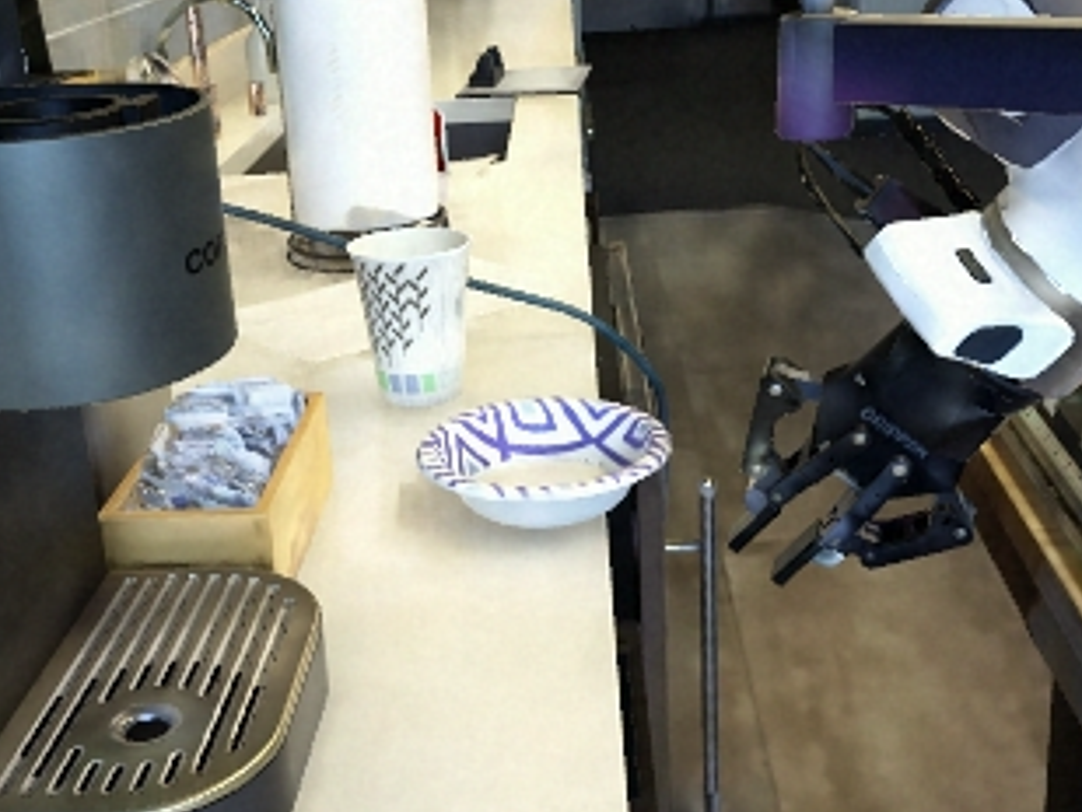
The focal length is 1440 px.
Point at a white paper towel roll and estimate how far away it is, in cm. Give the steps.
Position in the image: (372, 124)
Opposite edges: (280, 80), (430, 66)
Size in the image = √((430 - 280)² + (80 - 66)²) = 151 px
Actual size ≈ 14.1 cm
Depth = focal length × actual size / size in the image = 1440 × 14.1 / 151 = 134.5 cm
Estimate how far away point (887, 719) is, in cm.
212.7
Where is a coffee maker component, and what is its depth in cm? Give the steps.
Position in the image: (183, 663)
Opposite edges: (0, 735), (314, 735)
Size in the image = 314 - 0 = 314 px
Actual size ≈ 13.0 cm
Depth = focal length × actual size / size in the image = 1440 × 13.0 / 314 = 59.6 cm
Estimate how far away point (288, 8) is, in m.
1.321
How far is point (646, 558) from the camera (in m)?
1.077
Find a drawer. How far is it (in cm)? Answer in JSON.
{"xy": [625, 638], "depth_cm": 93.5}
